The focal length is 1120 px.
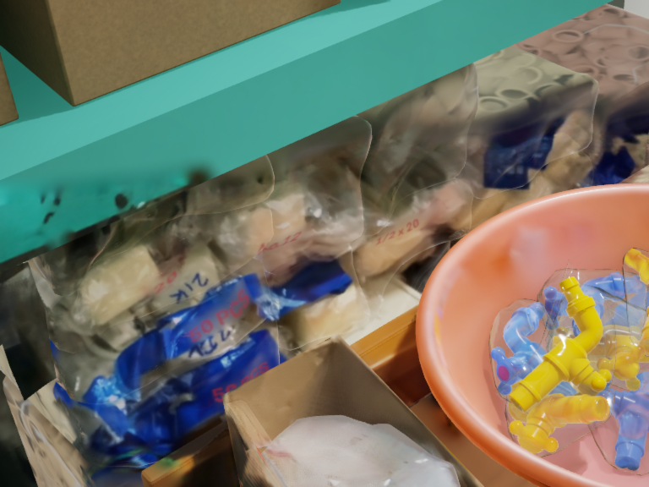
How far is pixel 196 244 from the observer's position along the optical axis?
2.717ft

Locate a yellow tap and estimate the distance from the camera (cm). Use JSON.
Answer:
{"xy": [582, 339], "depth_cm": 88.4}

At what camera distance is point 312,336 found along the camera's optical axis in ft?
3.100

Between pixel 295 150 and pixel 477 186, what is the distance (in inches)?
10.05

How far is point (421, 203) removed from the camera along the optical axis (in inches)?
39.21

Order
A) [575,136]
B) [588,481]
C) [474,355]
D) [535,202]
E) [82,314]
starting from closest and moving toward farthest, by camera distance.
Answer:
[588,481]
[82,314]
[474,355]
[535,202]
[575,136]

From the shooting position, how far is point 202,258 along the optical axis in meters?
0.831

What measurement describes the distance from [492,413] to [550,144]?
291 mm

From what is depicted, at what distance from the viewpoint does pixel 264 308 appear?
2.881 ft

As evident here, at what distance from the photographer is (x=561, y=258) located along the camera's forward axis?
3.250 ft

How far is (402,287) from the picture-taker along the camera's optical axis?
1.022 m

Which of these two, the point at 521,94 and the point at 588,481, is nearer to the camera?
the point at 588,481

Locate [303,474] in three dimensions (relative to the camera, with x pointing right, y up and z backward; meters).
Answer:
(-0.014, -0.156, -0.757)

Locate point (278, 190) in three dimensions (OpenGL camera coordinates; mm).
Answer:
(-34, 39, -817)

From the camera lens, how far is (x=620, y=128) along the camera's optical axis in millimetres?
1093

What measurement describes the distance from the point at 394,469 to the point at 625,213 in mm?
363

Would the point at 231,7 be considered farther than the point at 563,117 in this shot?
No

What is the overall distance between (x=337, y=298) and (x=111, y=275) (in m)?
0.223
